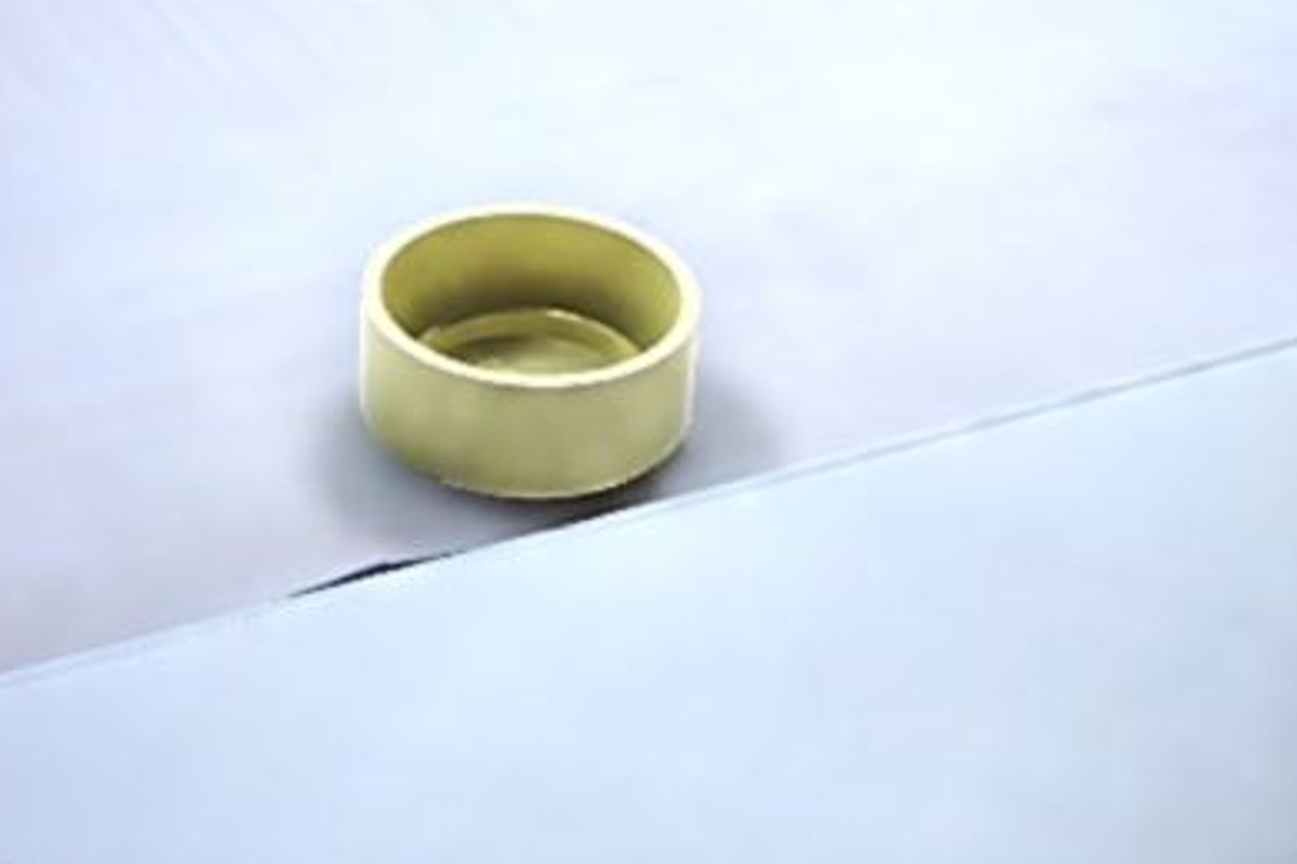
Please check if the yellow bottle cap's width goes beyond 5 cm.
[1] Yes
[2] No
Answer: 2
How far from the camera would you say the yellow bottle cap is?
[1] 38 cm
[2] 316 cm
[3] 76 cm
[4] 155 cm
Answer: 1
